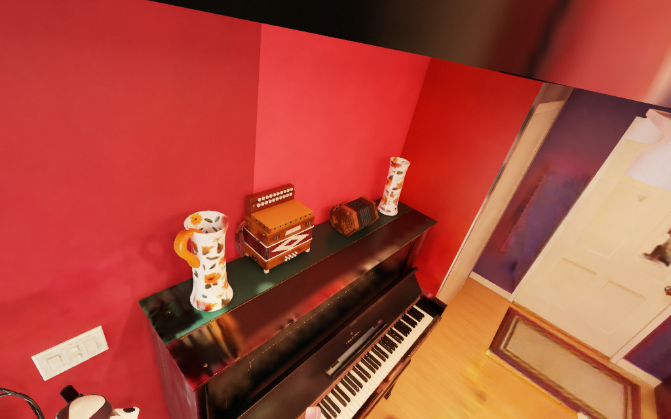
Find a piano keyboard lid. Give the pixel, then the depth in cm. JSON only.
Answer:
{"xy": [320, 359], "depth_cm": 138.5}

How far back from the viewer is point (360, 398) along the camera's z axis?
1416 millimetres

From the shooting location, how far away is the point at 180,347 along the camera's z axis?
2.974ft

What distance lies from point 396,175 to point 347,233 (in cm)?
47.0

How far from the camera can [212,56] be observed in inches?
33.82

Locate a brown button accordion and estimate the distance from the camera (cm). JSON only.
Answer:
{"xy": [269, 243], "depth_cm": 115.7}

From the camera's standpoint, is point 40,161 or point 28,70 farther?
point 40,161

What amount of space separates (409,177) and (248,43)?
1426 millimetres

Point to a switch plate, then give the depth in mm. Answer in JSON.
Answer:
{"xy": [39, 358], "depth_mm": 887}

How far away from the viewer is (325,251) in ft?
4.685

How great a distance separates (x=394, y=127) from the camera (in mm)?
1831

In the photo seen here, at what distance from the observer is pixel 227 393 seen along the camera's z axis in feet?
3.259

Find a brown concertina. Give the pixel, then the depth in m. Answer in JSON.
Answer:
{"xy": [351, 216], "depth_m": 1.497}

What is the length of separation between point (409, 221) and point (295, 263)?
825mm

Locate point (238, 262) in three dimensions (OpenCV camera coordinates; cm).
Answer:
(-40.9, 22.6, 125.8)

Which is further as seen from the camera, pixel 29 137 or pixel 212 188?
pixel 212 188

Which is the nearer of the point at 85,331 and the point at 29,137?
the point at 29,137

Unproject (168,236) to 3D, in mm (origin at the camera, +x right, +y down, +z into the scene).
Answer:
(-576, 94, 1024)

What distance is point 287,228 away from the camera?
3.935 ft

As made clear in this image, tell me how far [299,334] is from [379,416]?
1332 millimetres

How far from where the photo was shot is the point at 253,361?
1046 millimetres
